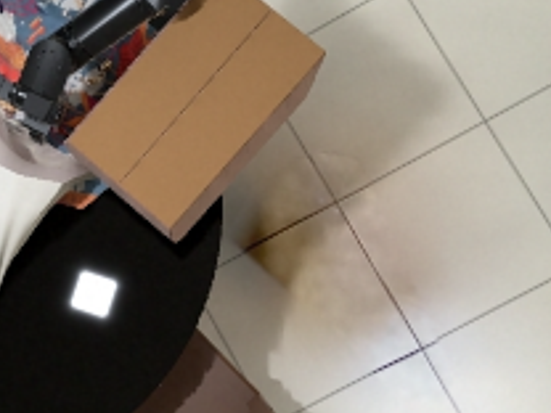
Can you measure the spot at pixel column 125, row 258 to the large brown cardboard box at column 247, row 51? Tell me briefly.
About 0.50 m.
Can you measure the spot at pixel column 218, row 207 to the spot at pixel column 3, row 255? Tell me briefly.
About 0.45 m.
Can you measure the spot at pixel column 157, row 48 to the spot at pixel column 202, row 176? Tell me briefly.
About 0.24 m.
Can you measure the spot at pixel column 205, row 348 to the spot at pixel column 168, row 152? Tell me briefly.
About 0.64 m.
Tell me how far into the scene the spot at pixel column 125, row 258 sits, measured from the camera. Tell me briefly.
The depth is 1.74 m.
